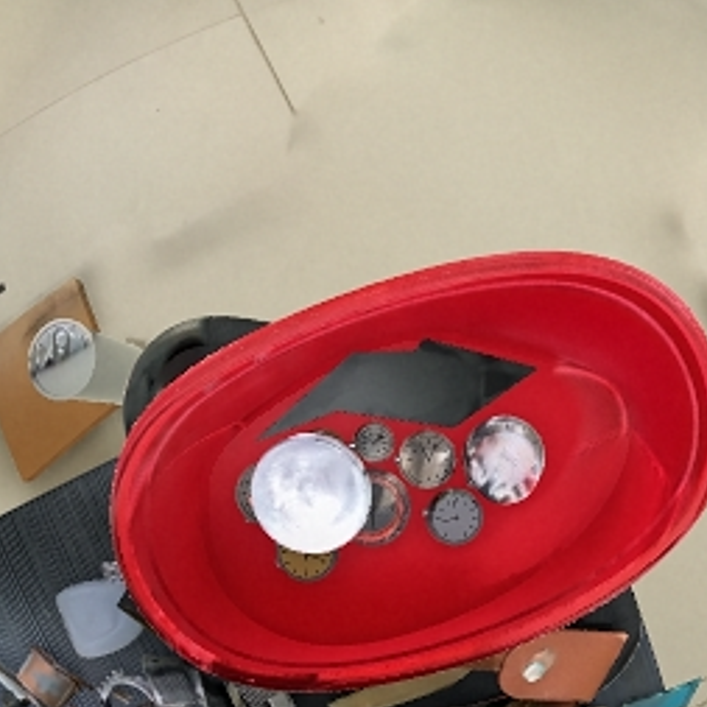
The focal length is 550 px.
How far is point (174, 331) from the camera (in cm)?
23.6
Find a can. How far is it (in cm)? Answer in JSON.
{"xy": [71, 359], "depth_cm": 37.8}
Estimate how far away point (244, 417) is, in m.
0.224
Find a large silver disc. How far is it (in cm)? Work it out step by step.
Pixel: (331, 498)
Opposite edges: (311, 433), (311, 552)
Apparent size = 552 − 433 = 119 px
Physical size ≈ 4.5 cm
Distance = focal length × physical size / apparent size = 550 × 4.5 / 119 = 20.8 cm
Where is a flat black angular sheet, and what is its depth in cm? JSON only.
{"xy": [448, 375], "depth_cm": 22.5}
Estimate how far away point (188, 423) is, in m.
0.187
